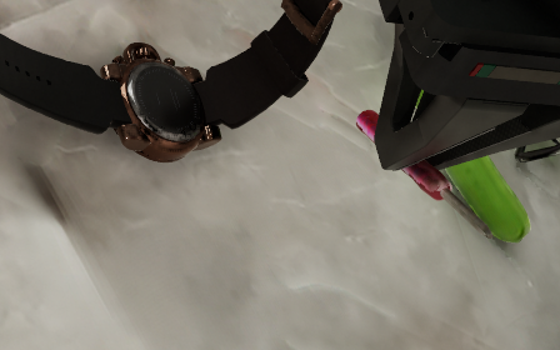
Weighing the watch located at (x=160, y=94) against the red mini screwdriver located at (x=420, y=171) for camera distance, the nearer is the red mini screwdriver.
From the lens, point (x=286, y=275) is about 56cm away.
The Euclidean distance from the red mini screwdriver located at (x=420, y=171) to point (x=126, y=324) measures 12cm.
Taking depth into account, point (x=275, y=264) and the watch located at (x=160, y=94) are 8cm apart.
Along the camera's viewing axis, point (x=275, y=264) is 56cm out.
